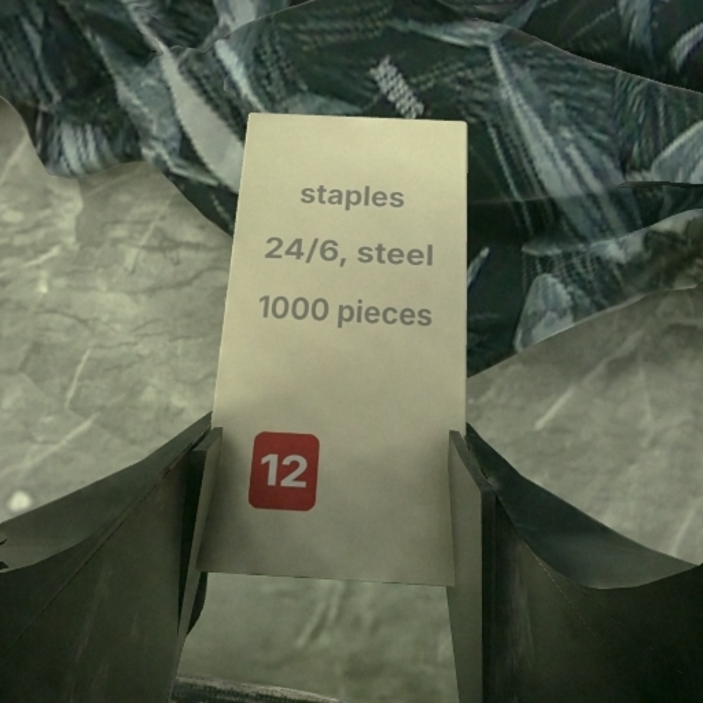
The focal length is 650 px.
Of the spot at pixel (116, 596) and the spot at pixel (122, 353), which one is farther from the camera? The spot at pixel (122, 353) sits farther back.
So how far away from us is the spot at pixel (429, 320) in this picture? (Unit: cm) The camera is 14.0 centimeters from the spot at pixel (429, 320).
Which is nearer to the camera, would you say: the spot at pixel (74, 360) or the spot at pixel (478, 611)? The spot at pixel (478, 611) is in front.
Could you estimate how far the spot at pixel (172, 422) is from the camera? (Unit: cm) Its depth is about 30.6 centimeters.
The spot at pixel (419, 556) is how far from the camera? (Unit: cm) 12.5 centimeters, roughly.
